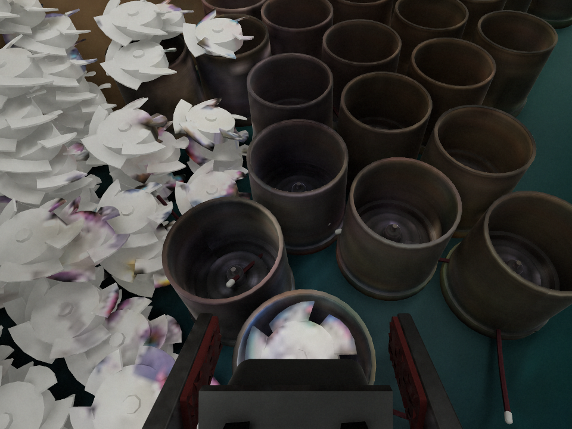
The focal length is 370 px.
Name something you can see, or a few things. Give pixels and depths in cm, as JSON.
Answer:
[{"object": "open cylindrical container", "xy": [552, 253], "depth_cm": 19.7}]

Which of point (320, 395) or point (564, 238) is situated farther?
point (564, 238)

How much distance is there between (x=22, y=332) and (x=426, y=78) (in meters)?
0.267

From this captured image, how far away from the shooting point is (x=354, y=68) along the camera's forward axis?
0.820 ft

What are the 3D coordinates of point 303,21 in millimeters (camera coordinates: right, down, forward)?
(16, -170, 321)

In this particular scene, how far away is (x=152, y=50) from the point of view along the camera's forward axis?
248mm

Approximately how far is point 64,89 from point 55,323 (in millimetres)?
150

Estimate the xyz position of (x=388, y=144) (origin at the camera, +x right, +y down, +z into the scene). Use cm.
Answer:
(6.2, -4.2, 21.8)

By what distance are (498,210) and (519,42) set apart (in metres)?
0.186

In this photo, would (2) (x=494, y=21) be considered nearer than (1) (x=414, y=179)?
No

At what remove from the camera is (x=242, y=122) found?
0.990 feet

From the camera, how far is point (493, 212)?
18.9 centimetres

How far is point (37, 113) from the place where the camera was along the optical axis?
0.664 feet

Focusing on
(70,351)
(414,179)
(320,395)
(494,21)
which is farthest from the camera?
(494,21)

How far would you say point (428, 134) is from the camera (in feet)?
0.865

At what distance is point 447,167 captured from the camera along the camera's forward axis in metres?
0.201

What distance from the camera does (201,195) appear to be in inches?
9.46

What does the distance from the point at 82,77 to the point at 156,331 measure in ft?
0.575
